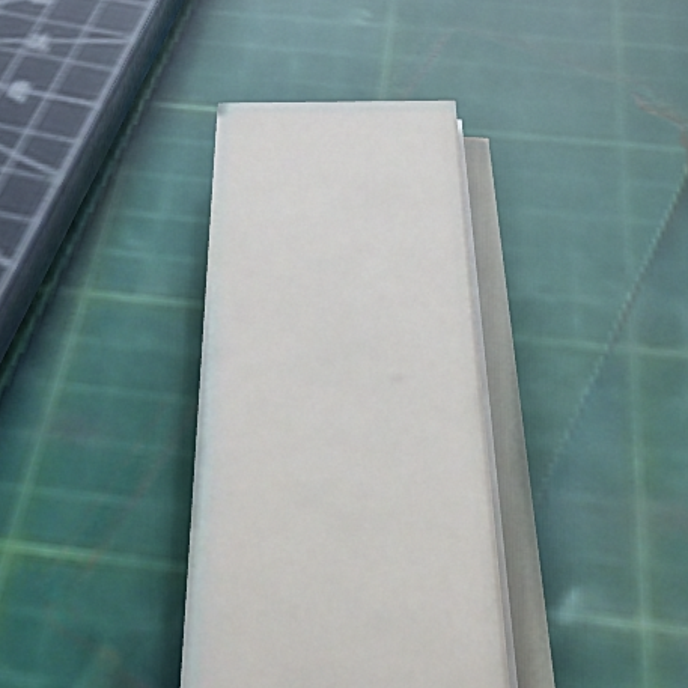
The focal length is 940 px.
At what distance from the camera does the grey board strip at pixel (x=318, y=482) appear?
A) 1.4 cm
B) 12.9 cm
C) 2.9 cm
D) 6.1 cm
B)
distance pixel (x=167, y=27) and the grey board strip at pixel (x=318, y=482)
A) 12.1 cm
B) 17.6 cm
A)
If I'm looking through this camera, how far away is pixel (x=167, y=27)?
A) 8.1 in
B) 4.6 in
A)
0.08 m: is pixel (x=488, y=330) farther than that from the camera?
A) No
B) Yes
B)
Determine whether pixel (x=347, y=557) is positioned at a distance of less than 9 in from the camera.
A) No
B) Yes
B)
